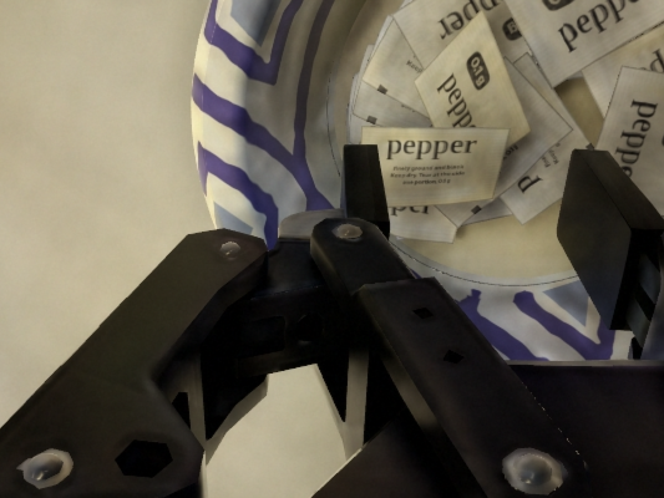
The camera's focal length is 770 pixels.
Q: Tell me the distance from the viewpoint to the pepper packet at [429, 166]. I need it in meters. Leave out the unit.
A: 0.190
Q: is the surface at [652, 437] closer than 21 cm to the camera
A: yes
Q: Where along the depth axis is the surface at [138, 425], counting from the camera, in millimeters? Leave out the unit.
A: 83
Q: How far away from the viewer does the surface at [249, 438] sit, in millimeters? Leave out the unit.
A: 243
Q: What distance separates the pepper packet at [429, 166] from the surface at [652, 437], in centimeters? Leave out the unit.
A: 11.1
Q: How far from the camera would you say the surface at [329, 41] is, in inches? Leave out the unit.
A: 7.3
